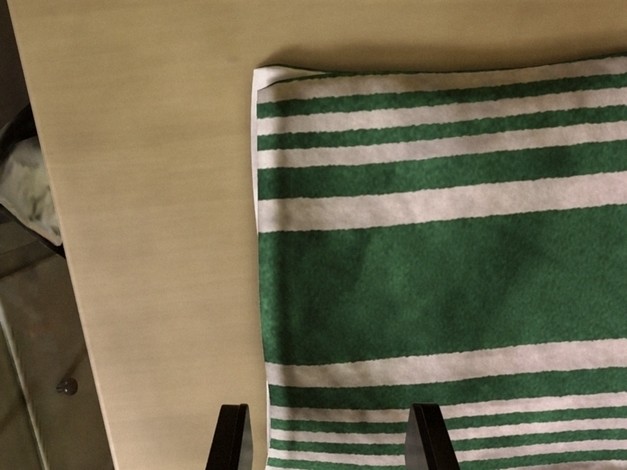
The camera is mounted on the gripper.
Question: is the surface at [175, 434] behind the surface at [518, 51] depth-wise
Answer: yes

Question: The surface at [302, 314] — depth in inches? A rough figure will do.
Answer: around 6 inches

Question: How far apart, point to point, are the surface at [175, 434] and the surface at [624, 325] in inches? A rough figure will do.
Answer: around 8 inches

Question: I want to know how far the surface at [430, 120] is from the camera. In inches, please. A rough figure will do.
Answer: around 6 inches

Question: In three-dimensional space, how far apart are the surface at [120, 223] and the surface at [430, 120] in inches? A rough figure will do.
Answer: around 5 inches

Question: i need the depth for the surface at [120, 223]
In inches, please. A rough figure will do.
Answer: around 6 inches

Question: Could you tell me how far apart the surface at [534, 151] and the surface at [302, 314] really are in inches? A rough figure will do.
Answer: around 4 inches

